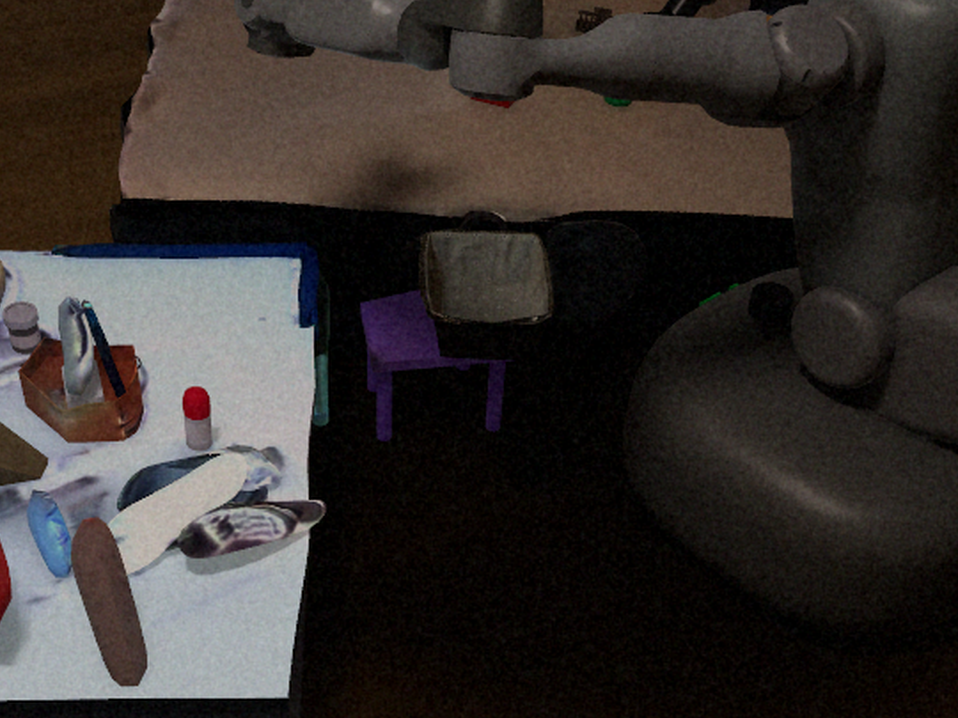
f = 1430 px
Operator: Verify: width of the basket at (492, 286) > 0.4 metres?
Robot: no
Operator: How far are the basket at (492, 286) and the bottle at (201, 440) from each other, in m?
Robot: 0.64
